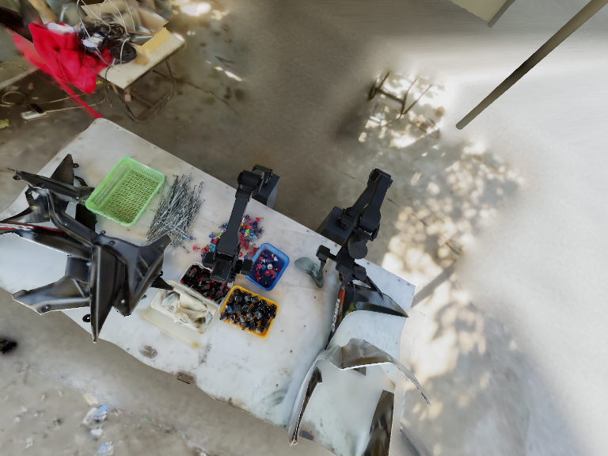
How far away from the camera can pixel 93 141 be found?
46.92 inches

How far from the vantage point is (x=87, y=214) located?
1.043 m

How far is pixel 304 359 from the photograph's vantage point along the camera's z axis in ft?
3.597

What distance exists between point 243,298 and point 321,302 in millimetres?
346

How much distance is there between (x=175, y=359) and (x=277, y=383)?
0.409 meters

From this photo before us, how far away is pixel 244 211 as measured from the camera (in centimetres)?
88.3

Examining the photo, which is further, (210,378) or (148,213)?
(148,213)

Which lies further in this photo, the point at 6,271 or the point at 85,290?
the point at 6,271

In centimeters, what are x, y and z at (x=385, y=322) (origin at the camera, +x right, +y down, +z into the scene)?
(37.7, 44.0, 121.2)

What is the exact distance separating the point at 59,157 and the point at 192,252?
0.709 metres

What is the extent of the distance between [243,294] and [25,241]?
0.860m

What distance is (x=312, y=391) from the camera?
0.994m

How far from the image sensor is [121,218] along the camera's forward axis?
43.62 inches

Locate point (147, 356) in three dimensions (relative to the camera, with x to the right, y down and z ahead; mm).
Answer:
(-595, 489, 992)

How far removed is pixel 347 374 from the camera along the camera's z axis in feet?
3.647

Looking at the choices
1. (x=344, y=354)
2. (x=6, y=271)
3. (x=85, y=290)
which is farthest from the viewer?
(x=6, y=271)

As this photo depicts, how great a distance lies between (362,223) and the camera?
831 millimetres

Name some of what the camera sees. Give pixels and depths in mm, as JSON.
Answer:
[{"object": "red bag", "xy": [47, 47], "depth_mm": 1331}, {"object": "blue bin", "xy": [264, 246], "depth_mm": 1176}, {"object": "black motorcycle panel", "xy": [137, 257], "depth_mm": 986}, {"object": "black fairing", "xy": [20, 222], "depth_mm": 942}, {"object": "green plastic basket", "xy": [128, 164], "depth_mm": 1147}, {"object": "black trim panel", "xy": [104, 301], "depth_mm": 869}]
